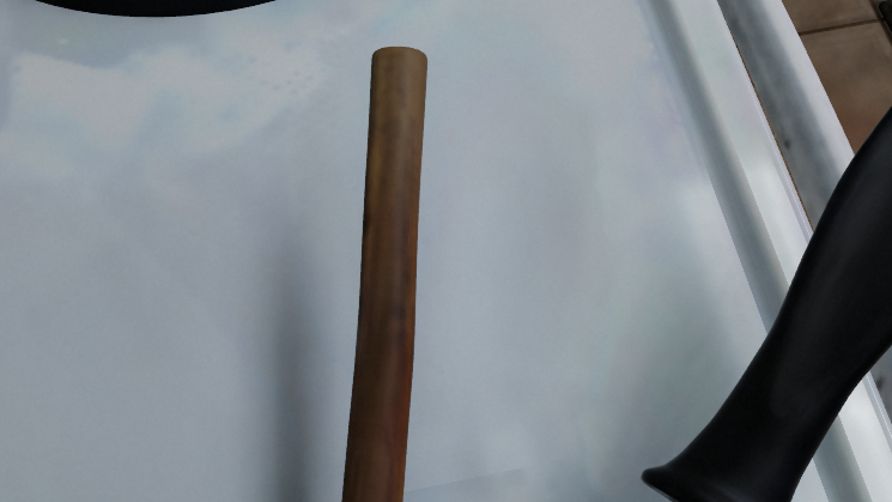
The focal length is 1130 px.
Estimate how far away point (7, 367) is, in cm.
33.7
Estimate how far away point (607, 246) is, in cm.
35.9
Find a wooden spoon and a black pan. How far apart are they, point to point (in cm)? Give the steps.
Wooden spoon: at (380, 491), depth ≈ 25.6 cm
Black pan: at (849, 300), depth ≈ 25.9 cm
Difference in the image plane ≈ 11.6 cm
Depth difference = 25.9 - 25.6 = 0.3 cm
Total distance = √(difference in the image plane² + depth difference²) = √(11.6² + 0.3²) = 11.6 cm
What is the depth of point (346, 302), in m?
0.35
